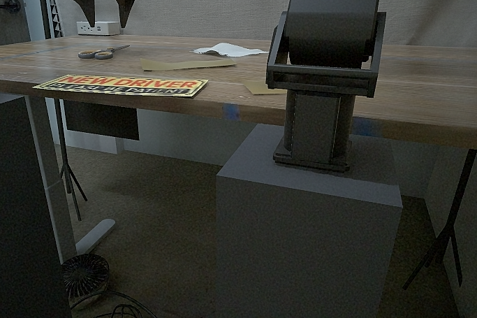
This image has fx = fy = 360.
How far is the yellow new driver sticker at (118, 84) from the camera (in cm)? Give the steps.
Actual span ≈ 26.7 cm
Edge pixels: (44, 82), (201, 88)
Span in pixels = √((201 - 44)² + (88 - 82)²) = 157 px
Distance = focal length × actual span / span in pixels = 360 × 26.7 / 157 = 61.2 cm
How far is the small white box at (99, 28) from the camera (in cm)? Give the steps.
Actual span ≈ 15.3 cm
Edge pixels: (77, 28), (119, 28)
Span in pixels = 119 - 77 = 42 px
Distance = focal length × actual span / span in pixels = 360 × 15.3 / 42 = 131.1 cm
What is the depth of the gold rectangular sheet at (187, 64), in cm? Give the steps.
Actual span ≈ 18.7 cm
Edge pixels: (141, 64), (233, 64)
Span in pixels = 233 - 141 = 92 px
Distance = focal length × actual span / span in pixels = 360 × 18.7 / 92 = 73.2 cm
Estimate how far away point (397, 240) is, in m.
1.593
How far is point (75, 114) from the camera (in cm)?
165.8
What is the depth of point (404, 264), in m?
1.449
